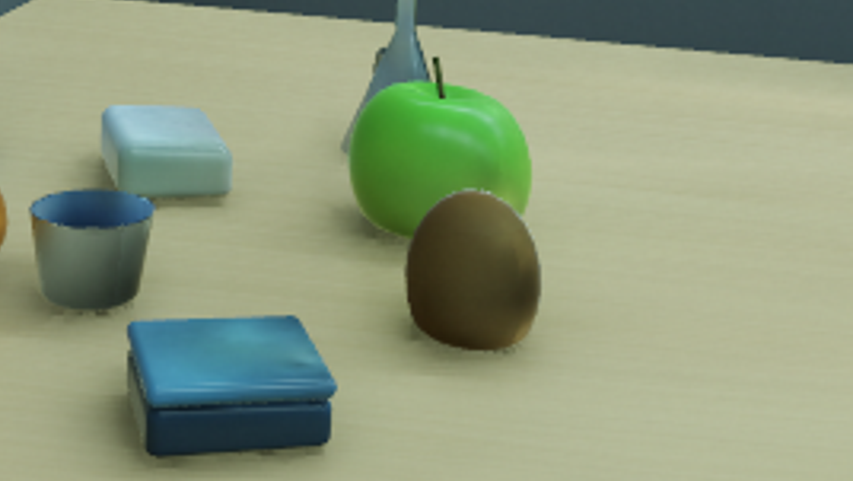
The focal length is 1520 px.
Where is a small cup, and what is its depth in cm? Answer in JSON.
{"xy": [100, 272], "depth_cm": 57.5}
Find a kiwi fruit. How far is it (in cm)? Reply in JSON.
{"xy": [475, 269], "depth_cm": 56.1}
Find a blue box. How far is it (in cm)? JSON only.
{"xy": [297, 422], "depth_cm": 48.1}
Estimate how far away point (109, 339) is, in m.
0.56
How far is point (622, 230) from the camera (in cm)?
72.6
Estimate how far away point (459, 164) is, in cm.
66.8
